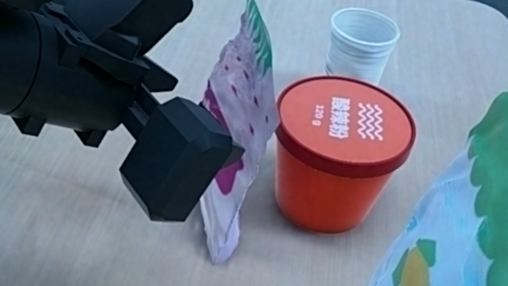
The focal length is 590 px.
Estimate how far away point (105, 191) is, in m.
0.547
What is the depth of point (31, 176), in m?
0.552
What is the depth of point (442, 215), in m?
0.279
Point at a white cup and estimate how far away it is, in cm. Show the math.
Position in the image: (371, 40)
Edges: (329, 39), (391, 52)
Size in pixels = √((391 - 329)² + (52 - 39)²) = 63 px
True size ≈ 6.4 cm
Distance = focal length · true size / size in pixels = 590 · 6.4 / 63 = 59.9 cm
